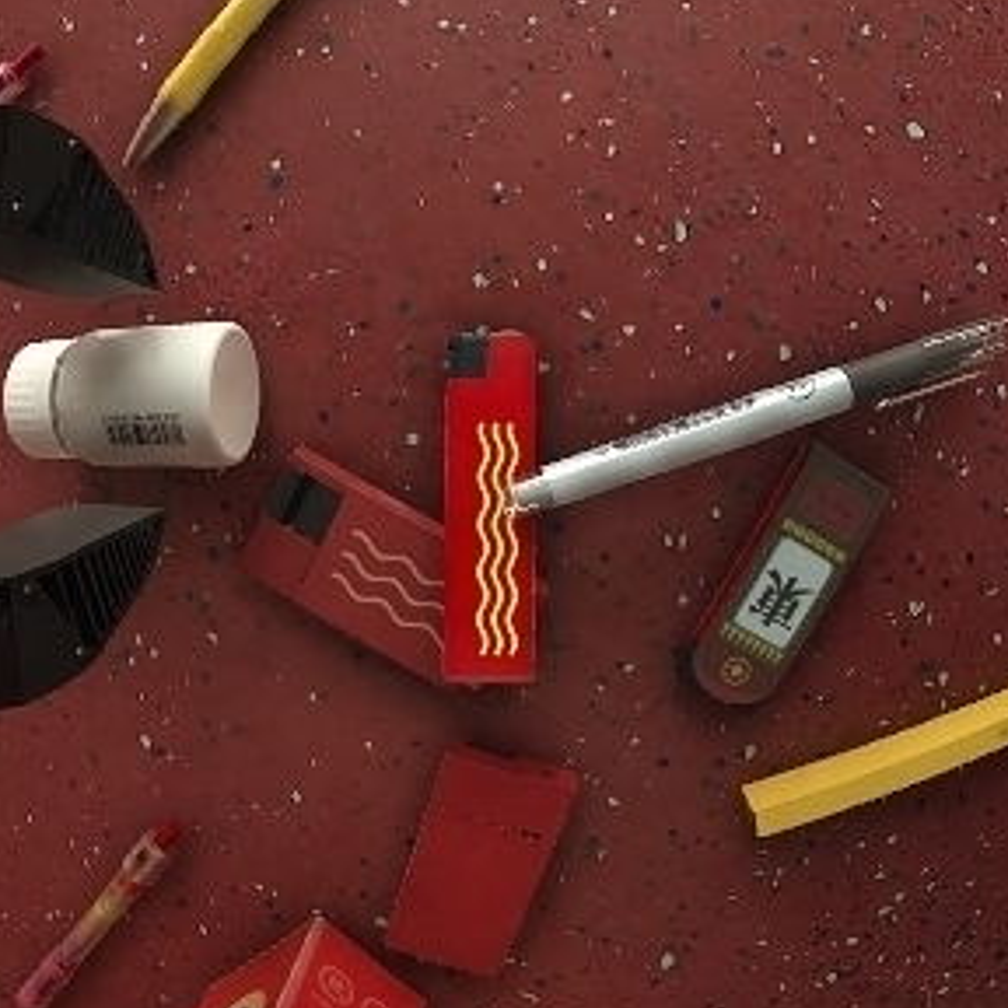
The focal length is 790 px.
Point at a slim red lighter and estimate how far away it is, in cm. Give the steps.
Location: (498, 400)
Endpoints: (489, 343), (489, 682)
Apparent size = 682 - 343 = 339 px
Real size: about 7.8 cm
Distance = focal length * real size / apparent size = 790 * 7.8 / 339 = 18.2 cm
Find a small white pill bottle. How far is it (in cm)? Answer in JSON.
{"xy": [211, 397], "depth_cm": 16.3}
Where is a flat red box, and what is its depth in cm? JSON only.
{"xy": [439, 908], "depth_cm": 19.7}
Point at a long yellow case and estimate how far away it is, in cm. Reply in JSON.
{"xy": [803, 792], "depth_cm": 18.1}
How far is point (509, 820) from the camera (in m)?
0.191
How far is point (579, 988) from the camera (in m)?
0.209
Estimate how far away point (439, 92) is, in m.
0.181
